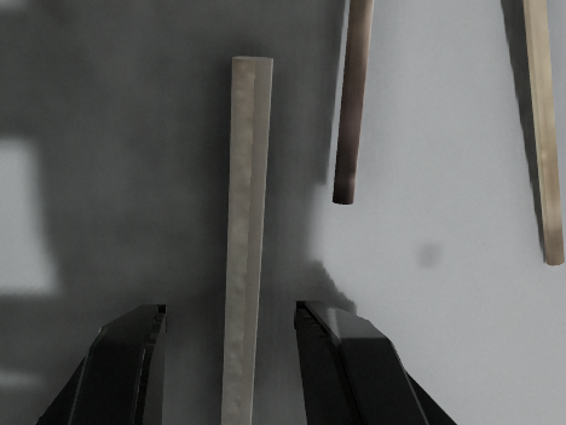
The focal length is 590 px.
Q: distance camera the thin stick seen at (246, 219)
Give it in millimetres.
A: 104 mm.
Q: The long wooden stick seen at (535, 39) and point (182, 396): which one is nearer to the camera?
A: The long wooden stick seen at (535, 39).
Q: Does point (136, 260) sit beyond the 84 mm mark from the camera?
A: Yes.
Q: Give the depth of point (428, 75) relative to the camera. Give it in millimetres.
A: 105 mm.
